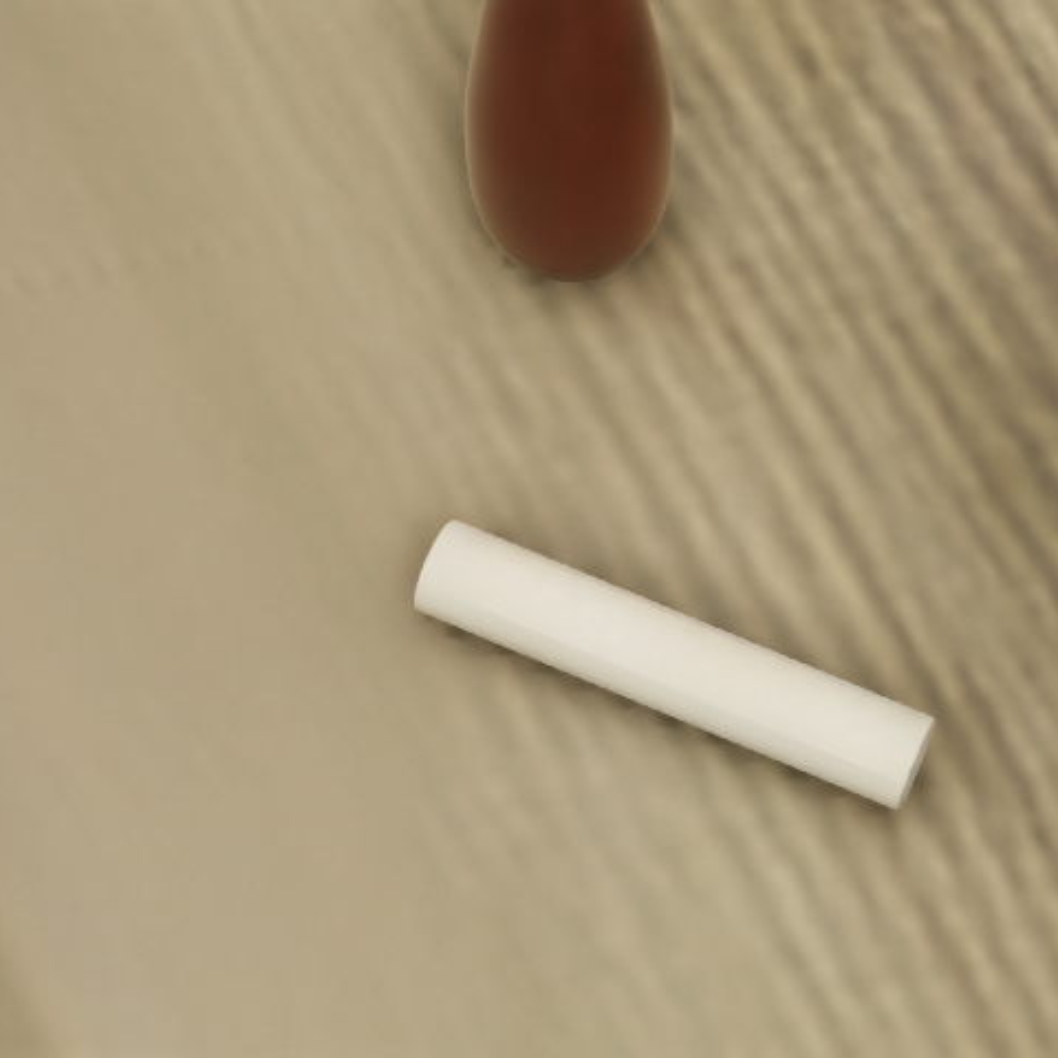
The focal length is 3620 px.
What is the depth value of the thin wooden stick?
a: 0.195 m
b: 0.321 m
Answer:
b
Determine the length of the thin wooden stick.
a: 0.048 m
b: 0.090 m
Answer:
a
